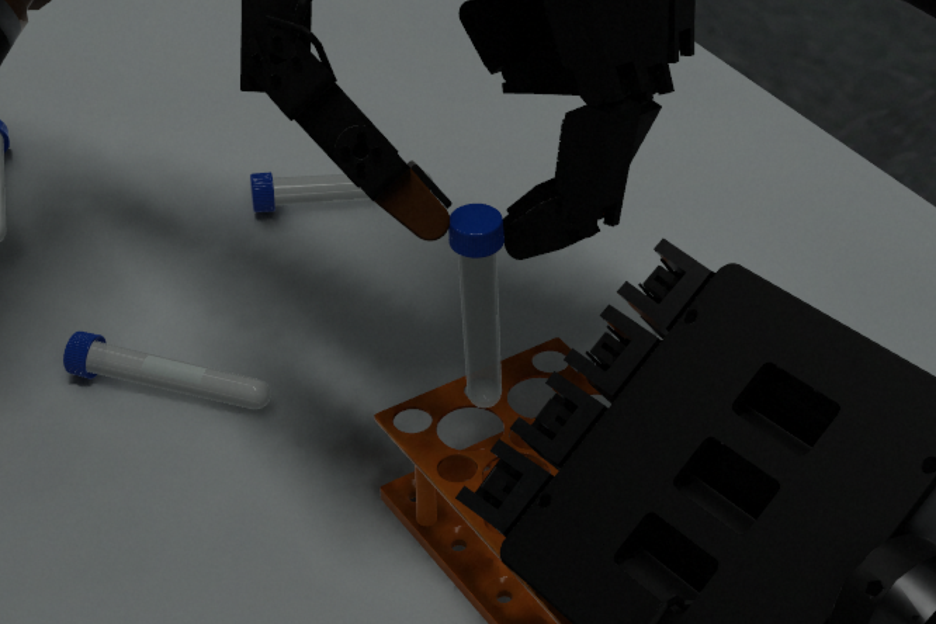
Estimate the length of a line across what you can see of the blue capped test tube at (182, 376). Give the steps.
Physical size ≈ 9.2 cm
Edge pixels: (87, 355), (270, 397)
Size in the image = √((270 - 87)² + (397 - 355)²) = 188 px
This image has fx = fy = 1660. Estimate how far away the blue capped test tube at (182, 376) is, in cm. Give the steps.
Depth = focal length × physical size / size in the image = 1660 × 9.2 / 188 = 81.2 cm
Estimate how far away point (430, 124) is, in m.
1.012
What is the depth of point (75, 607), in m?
0.706
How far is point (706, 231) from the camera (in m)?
0.951
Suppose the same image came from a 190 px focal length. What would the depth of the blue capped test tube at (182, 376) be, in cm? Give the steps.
Depth = focal length × physical size / size in the image = 190 × 9.2 / 188 = 9.3 cm
